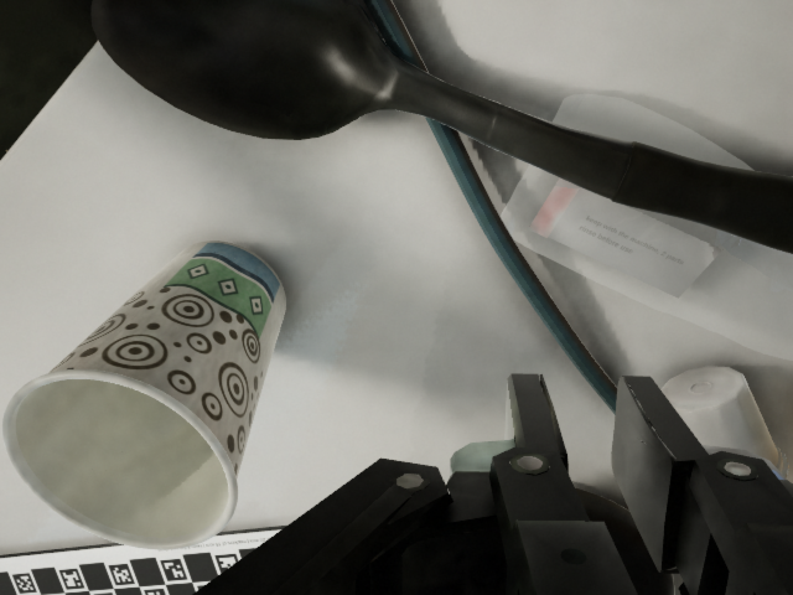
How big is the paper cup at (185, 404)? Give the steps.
True span ≈ 11.8 cm
Edge pixels: (57, 513), (282, 322)
Span in pixels = √((282 − 57)² + (513 − 322)²) = 295 px
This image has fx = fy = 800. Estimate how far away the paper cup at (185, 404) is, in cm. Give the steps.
Distance = focal length × true span / span in pixels = 800 × 11.8 / 295 = 32.0 cm
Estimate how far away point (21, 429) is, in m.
0.297
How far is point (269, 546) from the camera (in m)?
0.102
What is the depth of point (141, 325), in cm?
29.8
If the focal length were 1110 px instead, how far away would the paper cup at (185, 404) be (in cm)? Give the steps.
Distance = focal length × true span / span in pixels = 1110 × 11.8 / 295 = 44.4 cm
